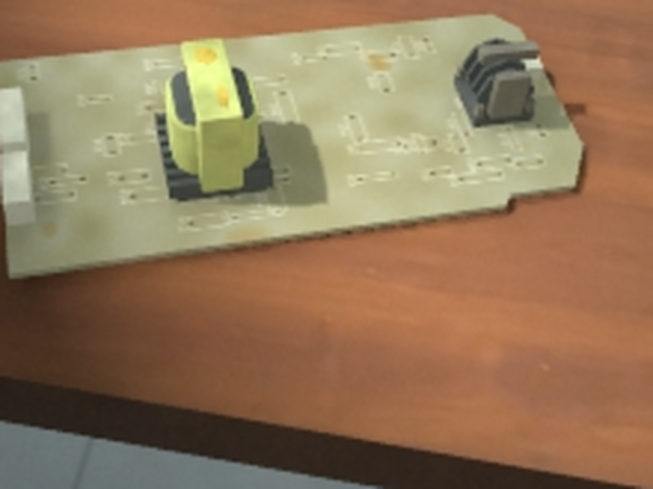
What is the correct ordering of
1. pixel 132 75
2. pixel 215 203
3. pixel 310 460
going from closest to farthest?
pixel 310 460, pixel 215 203, pixel 132 75

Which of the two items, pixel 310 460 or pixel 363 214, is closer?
pixel 310 460

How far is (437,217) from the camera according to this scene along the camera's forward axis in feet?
0.76

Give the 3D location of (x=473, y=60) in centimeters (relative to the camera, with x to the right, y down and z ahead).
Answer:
(3.5, -4.4, 25.0)

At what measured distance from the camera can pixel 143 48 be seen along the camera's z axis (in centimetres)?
26.0

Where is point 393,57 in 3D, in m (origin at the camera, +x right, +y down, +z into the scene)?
(0.017, -0.047, 0.263)

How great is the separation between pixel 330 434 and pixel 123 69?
109 mm

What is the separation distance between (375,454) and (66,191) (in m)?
0.09

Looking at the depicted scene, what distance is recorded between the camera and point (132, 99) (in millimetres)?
248

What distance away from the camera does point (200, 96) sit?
214 mm

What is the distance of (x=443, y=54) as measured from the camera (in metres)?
0.27

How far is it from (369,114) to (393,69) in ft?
0.06

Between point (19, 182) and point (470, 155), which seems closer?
point (19, 182)

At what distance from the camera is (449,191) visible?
23.5 cm

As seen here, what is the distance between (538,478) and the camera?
0.20 m

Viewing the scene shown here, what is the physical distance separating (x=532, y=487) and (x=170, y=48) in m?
0.14

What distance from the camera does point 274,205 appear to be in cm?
22.9
